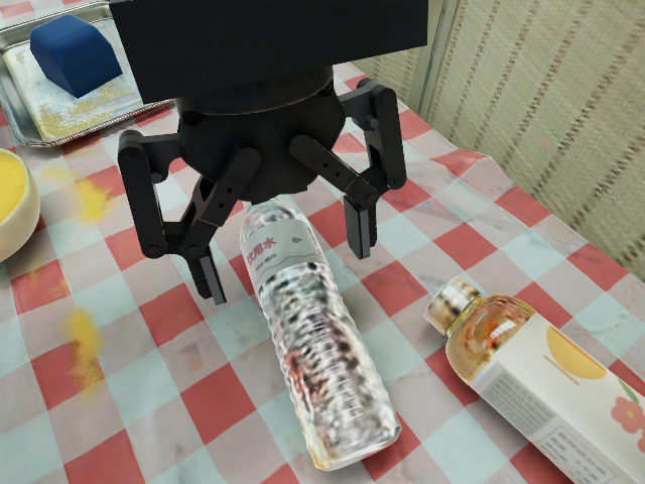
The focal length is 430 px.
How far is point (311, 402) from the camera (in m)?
0.248
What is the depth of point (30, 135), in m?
0.434
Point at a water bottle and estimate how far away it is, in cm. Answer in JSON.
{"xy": [313, 346], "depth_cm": 26.1}
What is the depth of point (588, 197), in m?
0.450
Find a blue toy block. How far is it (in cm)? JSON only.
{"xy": [72, 58], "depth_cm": 45.2}
